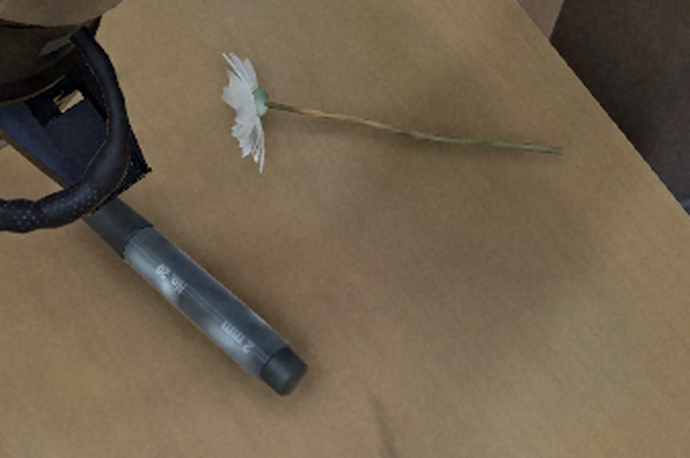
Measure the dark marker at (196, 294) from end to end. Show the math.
True span ≈ 10.1 cm
Opposite edges: (131, 237), (300, 385)
Span in the image = √((300 − 131)² + (385 − 237)²) = 225 px
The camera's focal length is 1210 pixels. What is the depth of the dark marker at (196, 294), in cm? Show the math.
Depth = focal length × true span / span in the image = 1210 × 10.1 / 225 = 54.3 cm
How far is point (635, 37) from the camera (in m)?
0.637
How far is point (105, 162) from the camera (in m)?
0.320
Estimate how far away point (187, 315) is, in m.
0.528
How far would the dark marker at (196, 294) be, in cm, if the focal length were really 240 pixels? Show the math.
Depth = focal length × true span / span in the image = 240 × 10.1 / 225 = 10.8 cm
